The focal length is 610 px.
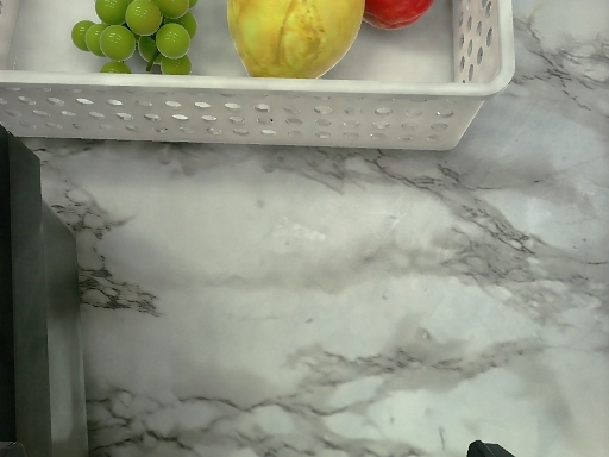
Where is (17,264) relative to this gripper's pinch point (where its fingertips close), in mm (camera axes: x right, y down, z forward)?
(-94, -26, 101)

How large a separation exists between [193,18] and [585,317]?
0.890 feet

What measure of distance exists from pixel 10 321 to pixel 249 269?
0.465 feet

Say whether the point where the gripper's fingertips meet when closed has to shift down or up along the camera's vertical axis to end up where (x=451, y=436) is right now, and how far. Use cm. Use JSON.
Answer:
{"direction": "down", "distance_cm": 6.4}

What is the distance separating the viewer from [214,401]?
1.027ft

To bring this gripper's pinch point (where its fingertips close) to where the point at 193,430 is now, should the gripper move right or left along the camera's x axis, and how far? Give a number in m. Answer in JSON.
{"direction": "left", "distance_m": 0.046}

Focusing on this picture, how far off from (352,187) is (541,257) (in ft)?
0.360

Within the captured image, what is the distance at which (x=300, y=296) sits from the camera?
32.7cm

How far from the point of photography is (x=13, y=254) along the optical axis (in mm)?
220

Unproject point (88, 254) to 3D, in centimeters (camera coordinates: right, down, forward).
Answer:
(-12.0, 1.4, 33.8)

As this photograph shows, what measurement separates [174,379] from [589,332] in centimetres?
21.8

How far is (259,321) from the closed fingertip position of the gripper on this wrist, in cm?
20.4

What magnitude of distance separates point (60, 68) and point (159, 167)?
0.296 feet

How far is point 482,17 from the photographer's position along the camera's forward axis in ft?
0.994

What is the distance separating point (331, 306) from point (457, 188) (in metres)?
0.098

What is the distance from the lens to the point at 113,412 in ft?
1.027

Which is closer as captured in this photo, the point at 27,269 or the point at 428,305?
the point at 27,269

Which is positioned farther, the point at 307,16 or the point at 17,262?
the point at 307,16

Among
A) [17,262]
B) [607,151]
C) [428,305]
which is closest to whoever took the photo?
[17,262]

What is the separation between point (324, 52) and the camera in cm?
31.7

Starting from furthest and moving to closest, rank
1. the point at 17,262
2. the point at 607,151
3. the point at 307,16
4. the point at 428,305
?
1. the point at 607,151
2. the point at 428,305
3. the point at 307,16
4. the point at 17,262

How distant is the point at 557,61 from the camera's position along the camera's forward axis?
1.193 feet

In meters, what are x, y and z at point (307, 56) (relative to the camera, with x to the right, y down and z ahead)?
(0.002, -0.089, 0.316)

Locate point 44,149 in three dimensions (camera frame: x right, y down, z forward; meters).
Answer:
(-0.153, -0.047, 0.358)

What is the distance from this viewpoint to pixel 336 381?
1.030 feet

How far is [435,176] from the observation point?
1.131 ft

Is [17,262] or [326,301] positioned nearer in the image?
[17,262]
